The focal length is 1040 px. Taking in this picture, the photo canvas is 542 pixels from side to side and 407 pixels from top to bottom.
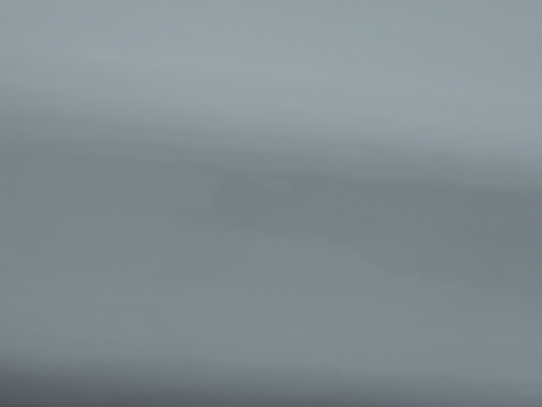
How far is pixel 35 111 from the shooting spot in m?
0.07

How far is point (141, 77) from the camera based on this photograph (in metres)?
0.07

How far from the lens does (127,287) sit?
64 millimetres

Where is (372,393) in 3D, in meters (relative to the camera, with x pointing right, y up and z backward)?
(0.006, -0.011, -0.062)

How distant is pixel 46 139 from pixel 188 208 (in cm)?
1.0

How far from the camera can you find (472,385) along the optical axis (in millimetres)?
61

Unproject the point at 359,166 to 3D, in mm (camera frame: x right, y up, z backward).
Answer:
(5, 2, -64)

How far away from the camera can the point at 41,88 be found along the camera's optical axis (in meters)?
0.07

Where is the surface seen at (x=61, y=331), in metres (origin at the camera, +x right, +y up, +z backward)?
(-0.013, -0.008, -0.064)

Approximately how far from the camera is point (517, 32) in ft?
0.22

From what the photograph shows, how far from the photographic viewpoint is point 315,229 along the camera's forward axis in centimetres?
6.4

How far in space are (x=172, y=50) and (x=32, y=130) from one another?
0.034 ft

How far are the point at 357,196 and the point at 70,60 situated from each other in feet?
0.07

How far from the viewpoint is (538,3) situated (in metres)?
0.07

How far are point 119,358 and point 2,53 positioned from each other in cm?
2.1

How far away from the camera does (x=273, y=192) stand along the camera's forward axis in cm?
6.4

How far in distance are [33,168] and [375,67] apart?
0.02 m
